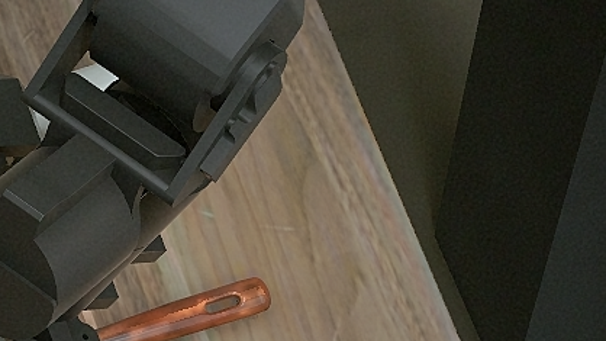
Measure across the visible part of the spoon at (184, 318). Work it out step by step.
Actual size ≈ 1.7 cm
Edge pixels: (178, 299), (189, 334)
Size in the image = √((189 - 178)² + (334 - 299)²) = 37 px
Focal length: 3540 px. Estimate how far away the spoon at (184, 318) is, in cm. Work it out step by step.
Depth = focal length × actual size / size in the image = 3540 × 1.7 / 37 = 162.6 cm
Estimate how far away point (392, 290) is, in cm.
163.3
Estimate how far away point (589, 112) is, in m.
2.120
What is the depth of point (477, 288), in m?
2.525
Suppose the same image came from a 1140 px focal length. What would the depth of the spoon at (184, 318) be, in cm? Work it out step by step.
Depth = focal length × actual size / size in the image = 1140 × 1.7 / 37 = 52.4 cm
